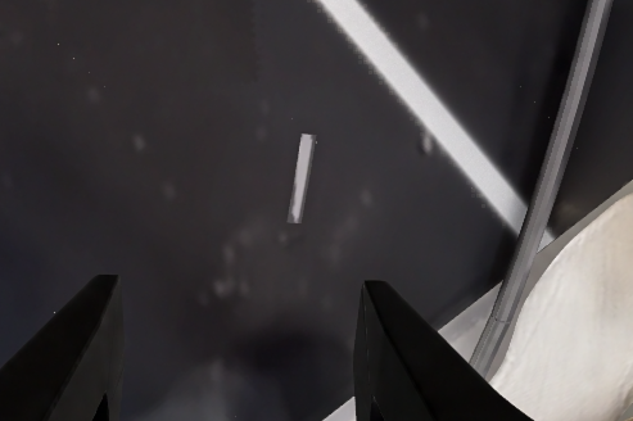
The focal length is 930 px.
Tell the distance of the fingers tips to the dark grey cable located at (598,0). That's about 177 mm.
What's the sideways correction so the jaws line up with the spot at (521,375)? It comes to 87 mm to the right.
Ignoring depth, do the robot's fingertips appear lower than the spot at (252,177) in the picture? Yes.
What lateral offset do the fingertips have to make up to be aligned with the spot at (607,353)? Estimate: 115 mm to the right.
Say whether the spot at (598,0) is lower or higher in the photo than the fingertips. In the photo, the spot at (598,0) appears higher than the fingertips.
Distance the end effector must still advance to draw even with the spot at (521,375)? 121 mm.
